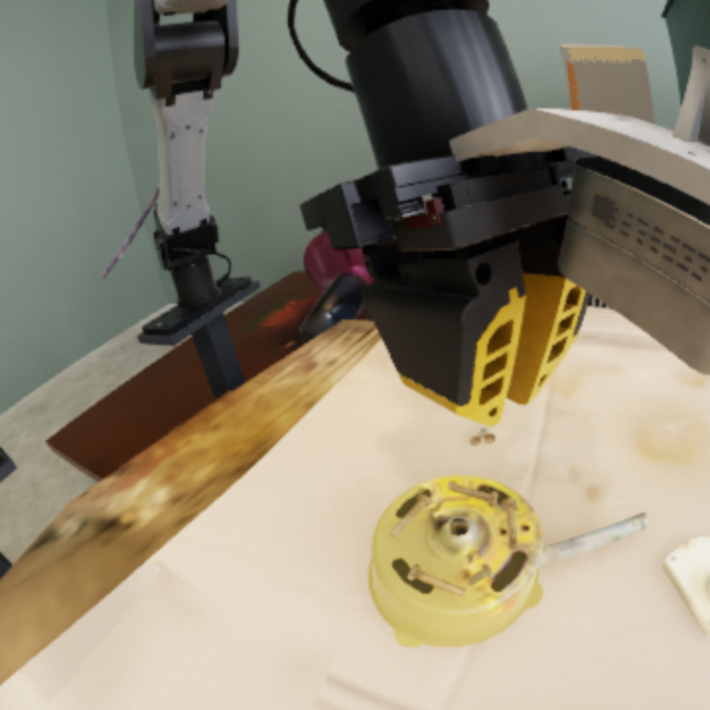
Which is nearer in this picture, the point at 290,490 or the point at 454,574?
the point at 454,574

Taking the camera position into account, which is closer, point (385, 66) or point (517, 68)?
point (385, 66)

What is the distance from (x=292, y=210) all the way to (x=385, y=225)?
181.5cm

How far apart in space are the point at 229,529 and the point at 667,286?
0.747ft

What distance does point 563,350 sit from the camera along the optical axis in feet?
0.44

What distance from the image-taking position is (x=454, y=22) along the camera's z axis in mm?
72

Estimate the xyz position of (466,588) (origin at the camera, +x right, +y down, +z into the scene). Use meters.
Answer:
(0.044, 0.091, 0.121)

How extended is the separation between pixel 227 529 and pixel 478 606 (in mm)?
148

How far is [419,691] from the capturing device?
4.25 inches

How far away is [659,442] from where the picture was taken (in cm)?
18.8

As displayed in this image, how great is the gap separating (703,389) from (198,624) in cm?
38.0

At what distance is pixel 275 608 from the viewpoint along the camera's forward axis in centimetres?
15.1

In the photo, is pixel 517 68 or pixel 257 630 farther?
pixel 517 68

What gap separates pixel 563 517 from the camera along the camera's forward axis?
168 mm

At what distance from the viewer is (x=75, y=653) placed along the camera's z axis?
11.3 centimetres

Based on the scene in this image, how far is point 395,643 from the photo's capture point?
0.426 ft

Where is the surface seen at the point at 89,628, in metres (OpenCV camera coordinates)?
(-0.141, 0.155, 0.129)
